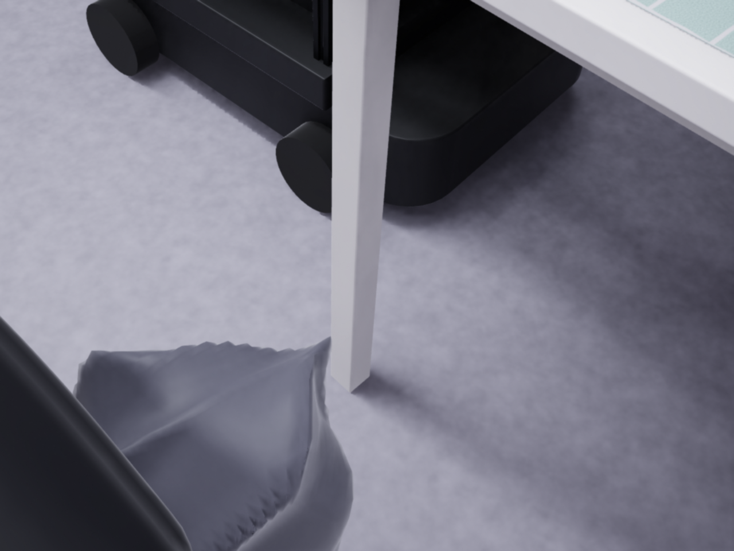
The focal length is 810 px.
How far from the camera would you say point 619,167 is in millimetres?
1425

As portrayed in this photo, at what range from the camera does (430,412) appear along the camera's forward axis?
1.123 meters

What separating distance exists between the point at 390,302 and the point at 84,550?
1025 mm

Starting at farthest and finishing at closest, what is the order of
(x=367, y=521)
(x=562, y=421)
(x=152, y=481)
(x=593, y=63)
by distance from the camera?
(x=562, y=421) > (x=367, y=521) > (x=593, y=63) > (x=152, y=481)

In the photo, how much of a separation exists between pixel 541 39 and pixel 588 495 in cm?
71.3

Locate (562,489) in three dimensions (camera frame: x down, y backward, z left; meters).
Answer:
(0.280, -1.064, -0.257)

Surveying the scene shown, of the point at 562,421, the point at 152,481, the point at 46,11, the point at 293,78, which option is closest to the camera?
the point at 152,481

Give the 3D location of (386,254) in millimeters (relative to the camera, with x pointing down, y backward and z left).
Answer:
(-33, -1288, -31)

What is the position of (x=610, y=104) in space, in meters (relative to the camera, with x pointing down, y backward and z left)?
(-0.322, -1.525, -0.457)

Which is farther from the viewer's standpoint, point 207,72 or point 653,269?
point 207,72

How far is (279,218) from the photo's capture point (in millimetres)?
1324

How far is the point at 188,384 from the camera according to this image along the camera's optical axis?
364mm

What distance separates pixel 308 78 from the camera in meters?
1.178

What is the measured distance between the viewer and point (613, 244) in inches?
51.93

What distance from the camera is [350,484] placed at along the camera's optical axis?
1.344ft

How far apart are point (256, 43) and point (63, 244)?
43.5cm

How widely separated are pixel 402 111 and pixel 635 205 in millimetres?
454

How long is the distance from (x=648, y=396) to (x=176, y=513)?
3.093 feet

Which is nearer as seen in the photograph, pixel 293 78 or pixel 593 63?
pixel 593 63

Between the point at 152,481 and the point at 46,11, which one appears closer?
the point at 152,481

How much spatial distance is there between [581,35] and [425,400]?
75.8cm

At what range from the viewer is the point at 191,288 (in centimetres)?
123.4

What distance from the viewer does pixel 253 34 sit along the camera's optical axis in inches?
47.70
